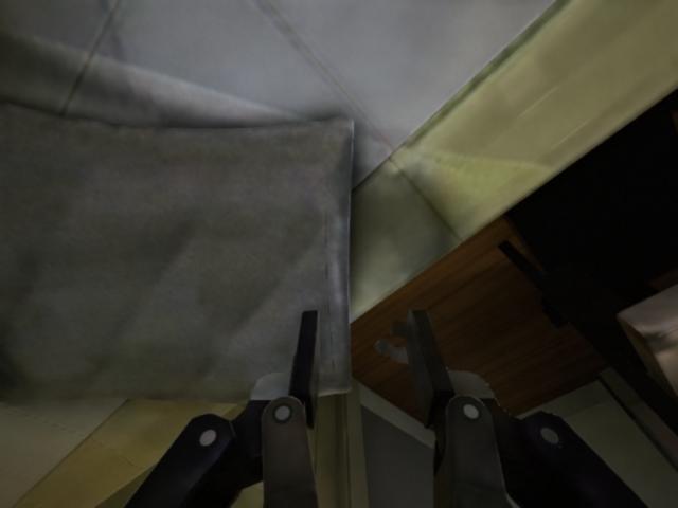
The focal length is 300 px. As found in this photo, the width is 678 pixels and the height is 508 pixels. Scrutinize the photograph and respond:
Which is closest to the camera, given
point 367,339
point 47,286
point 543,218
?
point 47,286

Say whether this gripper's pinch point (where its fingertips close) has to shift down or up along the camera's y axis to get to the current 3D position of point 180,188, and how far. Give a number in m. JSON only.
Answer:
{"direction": "up", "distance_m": 0.060}

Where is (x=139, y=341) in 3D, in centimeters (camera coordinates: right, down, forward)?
(-11.7, 5.1, 17.8)

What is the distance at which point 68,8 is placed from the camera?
108mm

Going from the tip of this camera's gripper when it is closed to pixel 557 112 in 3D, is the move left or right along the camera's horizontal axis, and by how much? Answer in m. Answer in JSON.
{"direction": "right", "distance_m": 0.077}

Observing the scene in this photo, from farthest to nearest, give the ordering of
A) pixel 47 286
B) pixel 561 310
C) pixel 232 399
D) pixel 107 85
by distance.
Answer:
pixel 561 310 → pixel 232 399 → pixel 47 286 → pixel 107 85

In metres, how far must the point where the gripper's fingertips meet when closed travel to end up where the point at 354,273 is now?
0.036

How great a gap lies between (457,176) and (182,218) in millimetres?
127

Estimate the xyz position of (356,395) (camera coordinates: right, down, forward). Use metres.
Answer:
(0.091, 0.733, 1.577)

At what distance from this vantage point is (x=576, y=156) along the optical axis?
0.127 meters

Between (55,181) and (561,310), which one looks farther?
(561,310)

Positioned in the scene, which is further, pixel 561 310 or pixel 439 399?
pixel 561 310

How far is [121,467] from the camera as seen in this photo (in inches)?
10.17

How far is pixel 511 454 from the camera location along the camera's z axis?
80 millimetres

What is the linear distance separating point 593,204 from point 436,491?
1107mm

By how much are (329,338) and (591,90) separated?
158 millimetres

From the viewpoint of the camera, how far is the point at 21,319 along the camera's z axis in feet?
0.568

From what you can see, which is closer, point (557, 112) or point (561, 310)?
point (557, 112)

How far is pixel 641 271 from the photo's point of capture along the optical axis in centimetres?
101.8

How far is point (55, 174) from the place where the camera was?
132mm

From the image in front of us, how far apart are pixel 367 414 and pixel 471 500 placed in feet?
5.574

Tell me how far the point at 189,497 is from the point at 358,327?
1.423m

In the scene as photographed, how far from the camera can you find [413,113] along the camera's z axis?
128 millimetres

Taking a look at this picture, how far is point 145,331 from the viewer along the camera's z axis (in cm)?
17.4

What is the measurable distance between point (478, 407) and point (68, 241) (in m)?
0.187

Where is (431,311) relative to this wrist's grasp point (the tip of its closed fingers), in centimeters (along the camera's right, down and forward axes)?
(42.0, 23.7, 128.1)

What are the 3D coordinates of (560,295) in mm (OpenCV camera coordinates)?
(242, 46, 331)
